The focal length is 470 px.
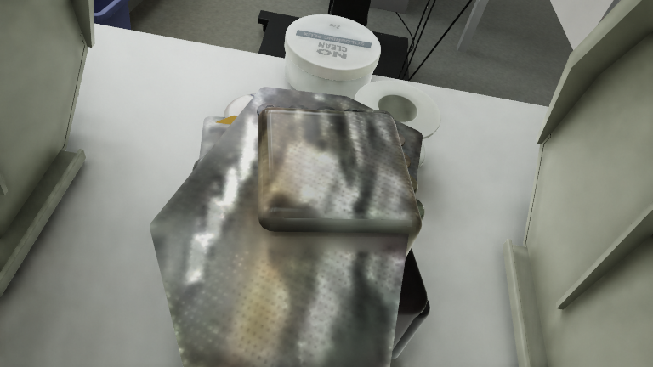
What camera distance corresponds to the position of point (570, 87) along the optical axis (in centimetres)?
22.8

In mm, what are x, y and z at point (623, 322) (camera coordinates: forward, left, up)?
(170, -107, -50)

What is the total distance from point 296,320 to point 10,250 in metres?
0.156

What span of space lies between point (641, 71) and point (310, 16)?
0.206 meters

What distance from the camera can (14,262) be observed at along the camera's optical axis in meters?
0.201

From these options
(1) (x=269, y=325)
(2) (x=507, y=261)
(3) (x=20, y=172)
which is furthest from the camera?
(2) (x=507, y=261)

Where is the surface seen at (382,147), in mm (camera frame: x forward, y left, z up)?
(164, -19, 13)

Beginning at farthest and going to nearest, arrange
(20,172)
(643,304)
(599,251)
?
1. (20,172)
2. (599,251)
3. (643,304)

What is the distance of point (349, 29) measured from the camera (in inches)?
12.72

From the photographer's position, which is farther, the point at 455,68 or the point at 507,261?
the point at 455,68

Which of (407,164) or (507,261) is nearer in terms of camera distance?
(407,164)

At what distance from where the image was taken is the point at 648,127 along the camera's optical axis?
7.03 inches

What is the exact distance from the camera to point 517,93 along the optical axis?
2097 millimetres

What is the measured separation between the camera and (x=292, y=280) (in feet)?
0.424

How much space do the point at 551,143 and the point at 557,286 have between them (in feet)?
0.257

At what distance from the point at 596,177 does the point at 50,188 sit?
0.832ft

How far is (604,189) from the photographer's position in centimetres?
19.7

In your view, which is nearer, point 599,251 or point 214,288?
point 214,288

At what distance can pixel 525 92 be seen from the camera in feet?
6.939

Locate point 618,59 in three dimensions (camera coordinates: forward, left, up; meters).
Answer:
(0.207, -0.128, 0.054)

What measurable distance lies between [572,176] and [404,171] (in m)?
0.112

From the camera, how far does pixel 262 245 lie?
13.5 cm

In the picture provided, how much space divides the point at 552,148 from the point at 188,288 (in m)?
0.205
